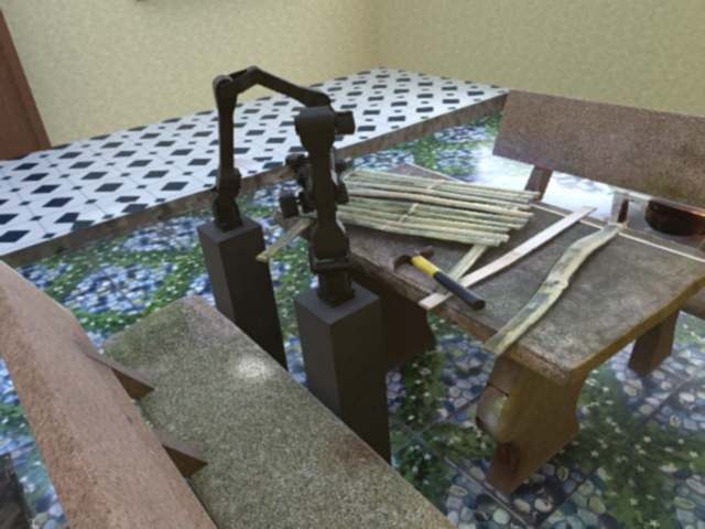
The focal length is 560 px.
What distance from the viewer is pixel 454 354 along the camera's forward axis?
6.417 feet

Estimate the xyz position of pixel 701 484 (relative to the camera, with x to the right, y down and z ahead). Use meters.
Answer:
(0.893, 0.563, 1.434)

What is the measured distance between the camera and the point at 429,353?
1971mm

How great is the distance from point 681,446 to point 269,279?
1252 mm

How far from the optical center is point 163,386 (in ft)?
4.491

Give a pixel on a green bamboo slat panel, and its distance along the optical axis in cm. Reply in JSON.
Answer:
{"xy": [449, 226], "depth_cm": 143.3}

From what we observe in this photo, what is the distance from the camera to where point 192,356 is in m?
1.440

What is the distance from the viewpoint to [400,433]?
5.451 ft

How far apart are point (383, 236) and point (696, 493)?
3.358 feet

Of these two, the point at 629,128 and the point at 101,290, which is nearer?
the point at 629,128

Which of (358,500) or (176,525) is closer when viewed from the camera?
(176,525)

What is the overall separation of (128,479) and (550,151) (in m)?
1.862

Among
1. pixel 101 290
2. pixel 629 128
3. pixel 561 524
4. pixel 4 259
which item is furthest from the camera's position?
pixel 4 259

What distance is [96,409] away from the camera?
936mm

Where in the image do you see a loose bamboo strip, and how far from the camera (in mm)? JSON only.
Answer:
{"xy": [563, 265], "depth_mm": 1255}

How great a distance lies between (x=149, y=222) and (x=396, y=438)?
2094 mm

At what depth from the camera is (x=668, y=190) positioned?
1816 millimetres

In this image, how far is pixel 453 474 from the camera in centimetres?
151.6

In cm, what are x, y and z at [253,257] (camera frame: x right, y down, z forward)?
(-28.6, -2.1, 162.2)
